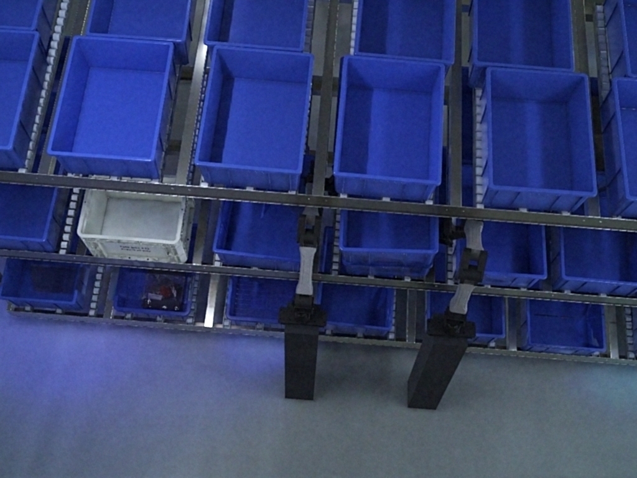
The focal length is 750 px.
[request] How far into the scene is pixel (232, 46), counting from the camera in meters? Number only.
[reply] 2.74
[request] How far into the scene is the blue bin located at (407, 268), counting from the camera in meters? Number only.
[reply] 3.09
[request] How far into the scene is pixel (390, 94), counting from the camera in meters? Number only.
[reply] 2.87
[request] How far into the scene is pixel (307, 58), counting from the camera in meters? Number only.
[reply] 2.74
[request] How far into the scene is pixel (349, 149), counting from the camera in meters? Number only.
[reply] 2.78
[request] How far into the scene is pixel (87, 43), counting from the camera in meters? Number only.
[reply] 2.76
[request] How far away does pixel (113, 12) sit from the point where this was shot in meters? Number only.
[reply] 2.99
